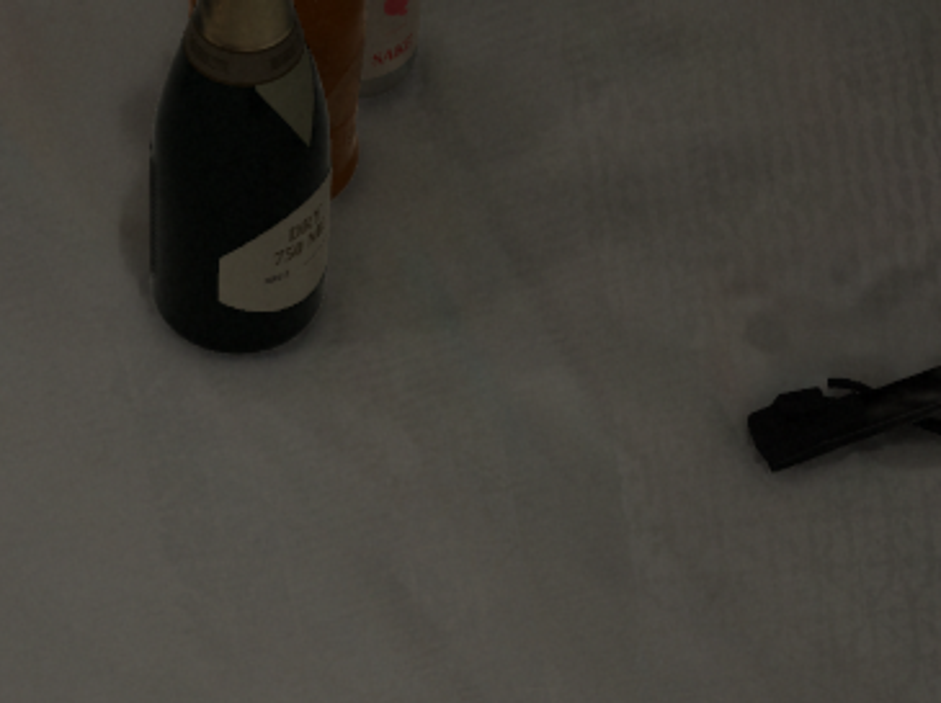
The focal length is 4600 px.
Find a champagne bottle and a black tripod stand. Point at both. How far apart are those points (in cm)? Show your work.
Champagne bottle: at (253, 274), depth ≈ 224.5 cm
Black tripod stand: at (803, 426), depth ≈ 225.0 cm
Gap in the image plane ≈ 27.8 cm
Depth gap = 225.0 − 224.5 = 0.5 cm
Distance = √(gap in the image plane² + depth gap²) = √(27.8² + 0.5²) = 27.8 cm
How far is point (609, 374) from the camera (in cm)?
229.6
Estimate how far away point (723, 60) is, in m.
2.432
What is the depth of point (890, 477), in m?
2.259
